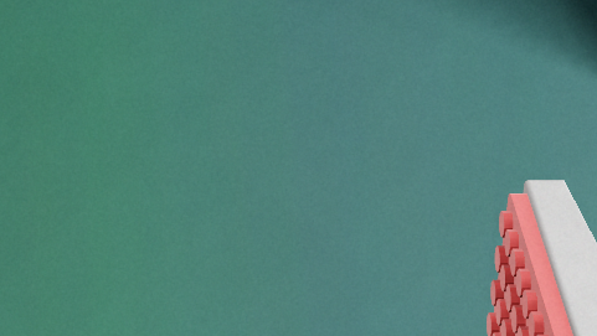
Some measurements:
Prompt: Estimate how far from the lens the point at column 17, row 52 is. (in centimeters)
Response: 86.7 cm.

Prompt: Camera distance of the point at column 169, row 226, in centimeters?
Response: 84.8 cm.

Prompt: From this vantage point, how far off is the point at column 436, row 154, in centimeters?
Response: 87.2 cm.

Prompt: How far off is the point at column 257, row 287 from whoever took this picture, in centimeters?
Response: 84.4 cm.

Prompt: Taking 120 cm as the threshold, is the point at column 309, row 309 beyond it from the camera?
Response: No.

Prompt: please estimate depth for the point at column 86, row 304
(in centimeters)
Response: 83.3 cm.

